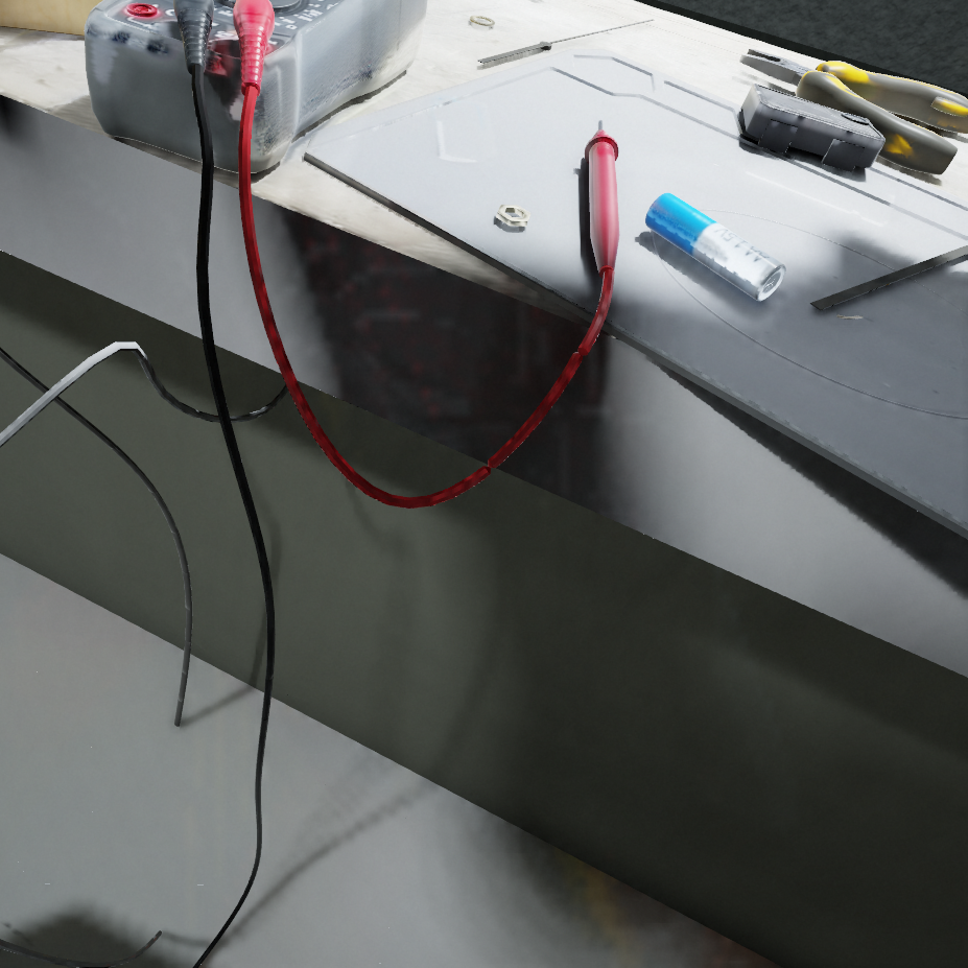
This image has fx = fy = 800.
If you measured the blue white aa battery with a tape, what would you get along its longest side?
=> Around 51 millimetres
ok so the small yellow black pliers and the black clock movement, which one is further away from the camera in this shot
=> The small yellow black pliers
